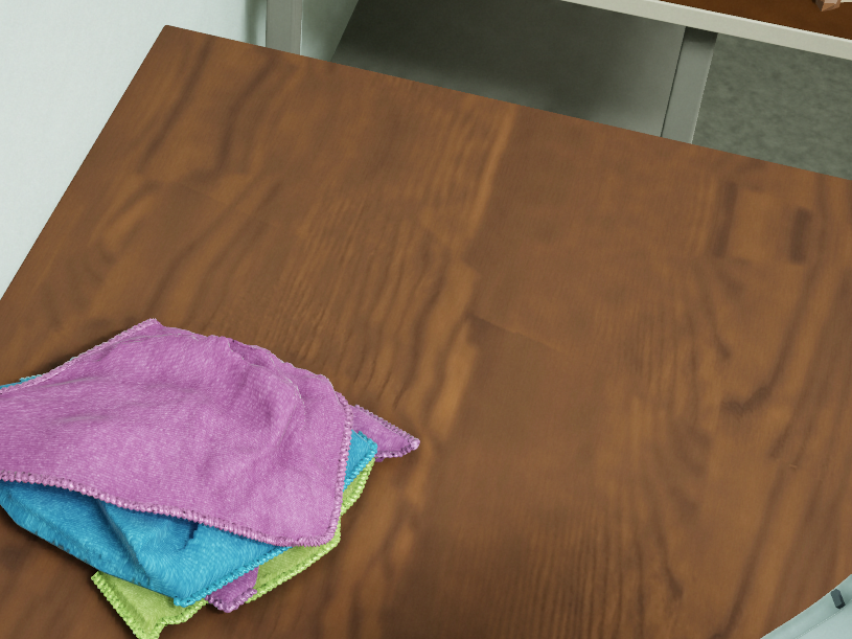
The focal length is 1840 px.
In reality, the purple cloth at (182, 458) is 0.234 m wide.
